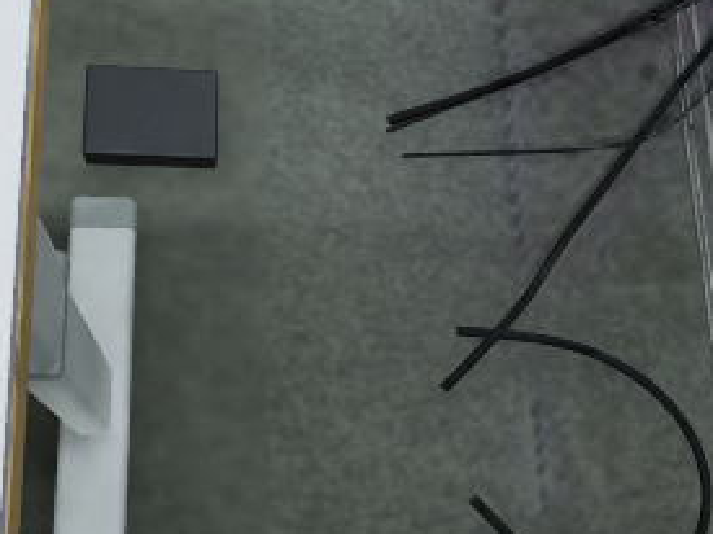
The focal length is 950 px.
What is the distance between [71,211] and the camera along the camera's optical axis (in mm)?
846

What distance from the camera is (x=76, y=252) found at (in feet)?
2.74

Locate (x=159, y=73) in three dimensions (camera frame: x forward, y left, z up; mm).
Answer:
(893, 182, 179)

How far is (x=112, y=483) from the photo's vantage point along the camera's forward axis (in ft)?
2.57

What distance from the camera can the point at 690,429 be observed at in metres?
0.89

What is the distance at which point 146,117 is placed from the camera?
879 millimetres

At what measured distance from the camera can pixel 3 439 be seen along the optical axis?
0.780ft

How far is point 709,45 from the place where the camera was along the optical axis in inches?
39.04

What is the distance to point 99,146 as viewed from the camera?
0.86 m

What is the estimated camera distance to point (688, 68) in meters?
0.98
